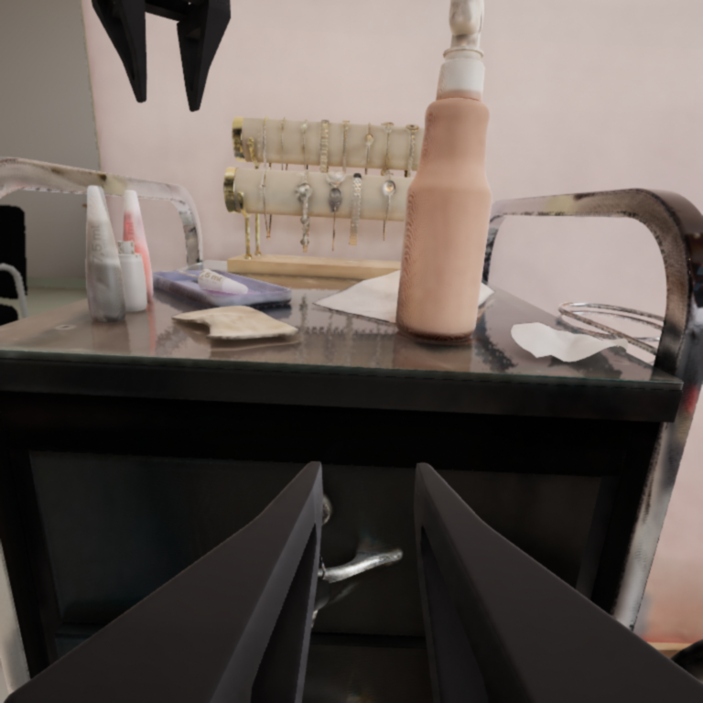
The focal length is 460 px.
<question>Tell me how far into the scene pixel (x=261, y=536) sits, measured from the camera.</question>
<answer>Looks like 72 mm.</answer>
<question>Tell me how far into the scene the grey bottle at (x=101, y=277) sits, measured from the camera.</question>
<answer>Looks like 298 mm.</answer>
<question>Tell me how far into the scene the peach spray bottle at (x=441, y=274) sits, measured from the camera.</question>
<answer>Looks like 290 mm.</answer>
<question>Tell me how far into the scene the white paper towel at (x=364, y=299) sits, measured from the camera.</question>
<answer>Looks like 407 mm.</answer>
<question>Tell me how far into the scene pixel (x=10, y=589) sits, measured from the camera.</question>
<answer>Looks like 308 mm.</answer>
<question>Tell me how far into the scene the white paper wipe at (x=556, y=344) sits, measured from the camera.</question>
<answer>Looks like 282 mm.</answer>
